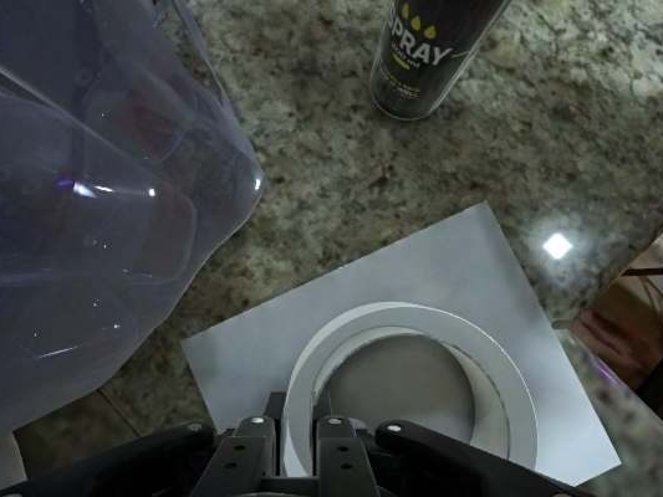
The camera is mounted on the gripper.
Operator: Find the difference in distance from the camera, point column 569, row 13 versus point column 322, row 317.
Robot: It's 9.1 cm deeper.
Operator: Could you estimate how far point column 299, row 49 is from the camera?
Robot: The depth is 25.7 cm.
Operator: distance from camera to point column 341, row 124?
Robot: Somewhere near 25.4 cm.
